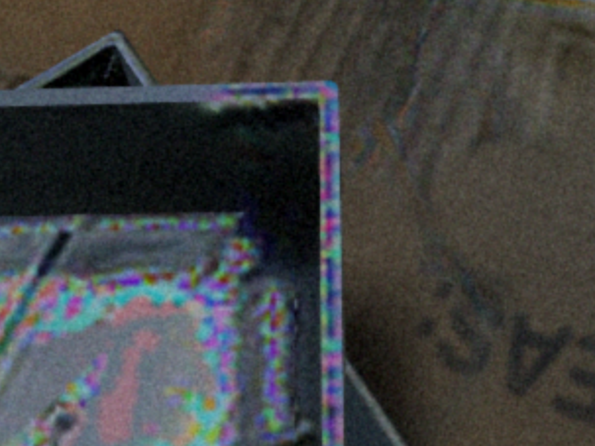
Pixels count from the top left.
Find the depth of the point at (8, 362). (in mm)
I'd say 142 millimeters.
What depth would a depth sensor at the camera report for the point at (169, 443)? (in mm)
Roughly 136 millimeters.
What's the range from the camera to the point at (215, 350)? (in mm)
Close to 140 millimeters.
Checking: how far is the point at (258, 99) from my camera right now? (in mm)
Looks like 125 millimeters.
